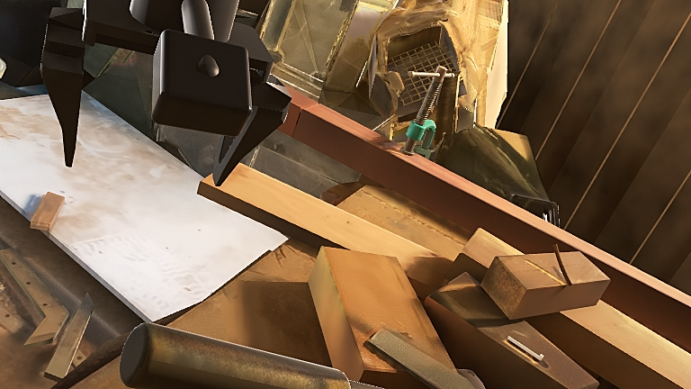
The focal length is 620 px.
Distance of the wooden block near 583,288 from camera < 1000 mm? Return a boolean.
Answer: true
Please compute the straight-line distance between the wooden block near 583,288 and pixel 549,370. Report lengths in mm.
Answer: Estimated: 116 mm.
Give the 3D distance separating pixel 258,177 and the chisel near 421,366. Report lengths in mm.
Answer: Roughly 316 mm.
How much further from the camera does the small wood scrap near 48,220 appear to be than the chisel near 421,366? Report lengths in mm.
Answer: 1073 mm farther.
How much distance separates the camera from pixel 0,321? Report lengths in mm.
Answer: About 1415 mm.
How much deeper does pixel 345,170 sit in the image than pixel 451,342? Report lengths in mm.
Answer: Something like 1300 mm.
